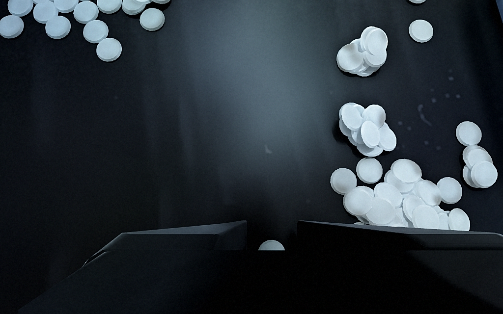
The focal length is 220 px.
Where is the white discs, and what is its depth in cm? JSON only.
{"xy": [368, 134], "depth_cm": 12.0}
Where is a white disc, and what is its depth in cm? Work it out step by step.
Location: (448, 187)
Endpoints: (446, 177), (454, 203)
Apparent size = √((454 − 446)² + (203 − 177)²) = 27 px
Actual size ≈ 1.6 cm
Depth = focal length × actual size / apparent size = 220 × 1.6 / 27 = 13.0 cm
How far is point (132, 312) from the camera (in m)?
0.024
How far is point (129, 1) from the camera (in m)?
0.136
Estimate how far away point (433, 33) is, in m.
0.139
